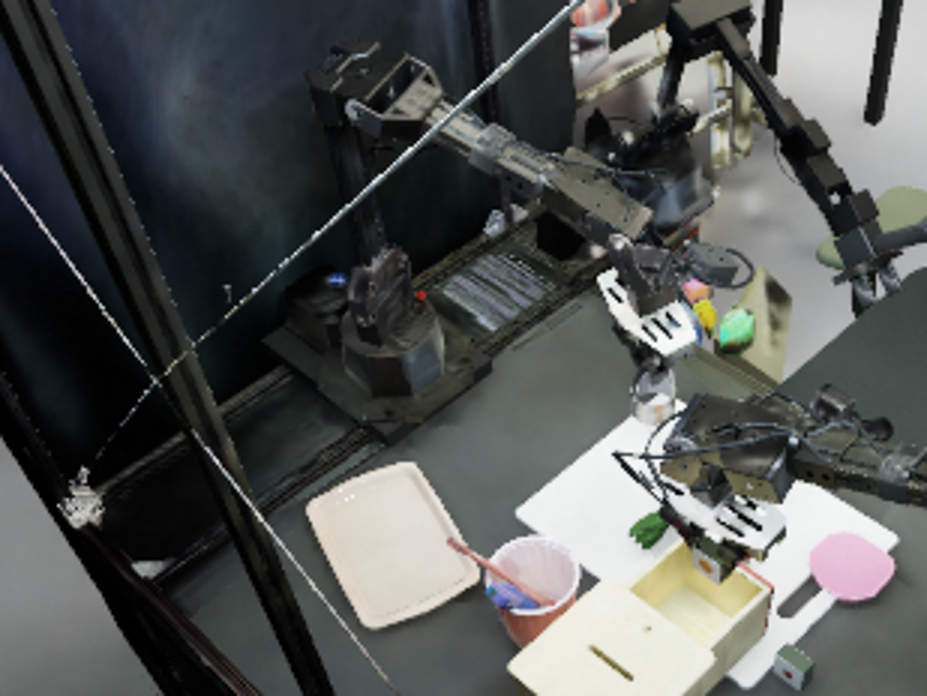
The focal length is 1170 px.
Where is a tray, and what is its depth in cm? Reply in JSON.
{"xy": [385, 517], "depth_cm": 143.4}
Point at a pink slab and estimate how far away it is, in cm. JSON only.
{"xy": [859, 577], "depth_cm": 131.6}
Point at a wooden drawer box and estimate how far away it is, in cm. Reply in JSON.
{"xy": [619, 658], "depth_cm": 115.8}
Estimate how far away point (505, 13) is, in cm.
169.1
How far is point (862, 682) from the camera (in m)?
1.245
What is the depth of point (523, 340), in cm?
162.1
